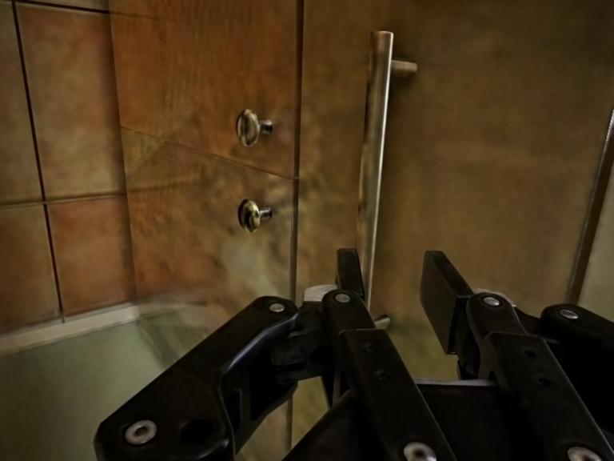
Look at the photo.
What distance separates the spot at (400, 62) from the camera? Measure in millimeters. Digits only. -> 228
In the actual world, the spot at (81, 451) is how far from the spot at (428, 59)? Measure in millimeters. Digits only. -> 681
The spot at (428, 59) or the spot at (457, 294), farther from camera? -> spot at (428, 59)
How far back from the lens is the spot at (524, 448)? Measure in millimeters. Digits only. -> 76
